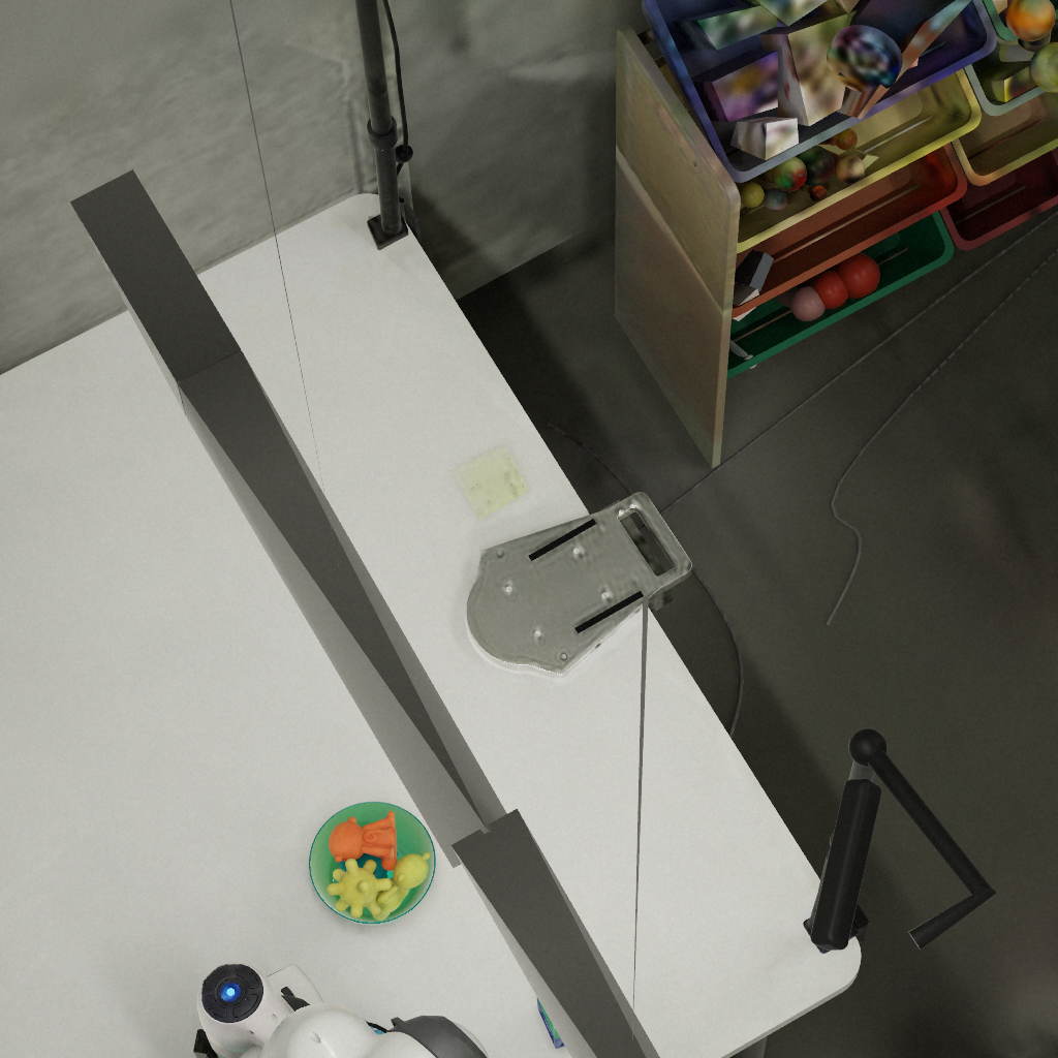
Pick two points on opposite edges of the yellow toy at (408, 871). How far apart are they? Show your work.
Physical size: about 8.4 cm
Edges: (378, 903), (427, 852)
Size in the image = sqrt((427 - 378)^2 + (903 - 852)^2) = 71 px
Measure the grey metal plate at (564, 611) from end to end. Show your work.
Physical size: about 28.4 cm
Edges: (476, 646), (664, 520)
Size in the image = sqrt((664 - 476)^2 + (646 - 520)^2) = 226 px
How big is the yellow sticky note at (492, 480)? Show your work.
Physical size: about 7.4 cm
Edges: (465, 494), (517, 468)
Size in the image = sqrt((517 - 465)^2 + (494 - 468)^2) = 58 px
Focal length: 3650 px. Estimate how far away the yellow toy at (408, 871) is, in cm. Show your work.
Distance from the camera = focal length * physical size / size in the image = 3650 * 8.4 / 71 = 431.8 cm
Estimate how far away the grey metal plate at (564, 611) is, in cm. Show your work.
Distance from the camera = focal length * physical size / size in the image = 3650 * 28.4 / 226 = 458.7 cm
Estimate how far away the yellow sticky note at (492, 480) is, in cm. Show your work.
Distance from the camera = focal length * physical size / size in the image = 3650 * 7.4 / 58 = 465.7 cm
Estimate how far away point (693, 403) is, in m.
5.273
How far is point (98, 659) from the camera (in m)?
4.497
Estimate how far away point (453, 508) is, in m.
4.561
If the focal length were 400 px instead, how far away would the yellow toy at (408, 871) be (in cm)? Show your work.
Distance from the camera = focal length * physical size / size in the image = 400 * 8.4 / 71 = 47.3 cm
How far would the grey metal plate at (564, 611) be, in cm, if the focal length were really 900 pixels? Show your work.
Distance from the camera = focal length * physical size / size in the image = 900 * 28.4 / 226 = 113.1 cm
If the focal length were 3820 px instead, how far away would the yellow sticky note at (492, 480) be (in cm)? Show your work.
Distance from the camera = focal length * physical size / size in the image = 3820 * 7.4 / 58 = 487.4 cm
